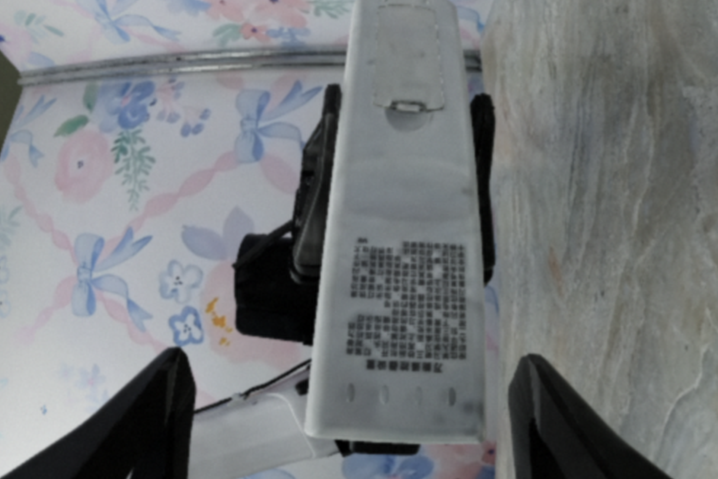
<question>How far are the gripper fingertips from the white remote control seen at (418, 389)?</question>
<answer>2.3cm</answer>
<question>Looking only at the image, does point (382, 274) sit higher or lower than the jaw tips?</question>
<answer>higher</answer>
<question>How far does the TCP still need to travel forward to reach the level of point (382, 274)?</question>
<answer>3.6cm</answer>
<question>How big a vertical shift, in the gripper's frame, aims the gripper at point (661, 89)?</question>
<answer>up by 2.0cm</answer>
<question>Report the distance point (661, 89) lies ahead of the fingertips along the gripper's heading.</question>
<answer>17.9cm</answer>
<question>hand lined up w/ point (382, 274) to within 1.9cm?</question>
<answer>yes</answer>
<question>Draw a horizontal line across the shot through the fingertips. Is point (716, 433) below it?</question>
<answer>yes</answer>
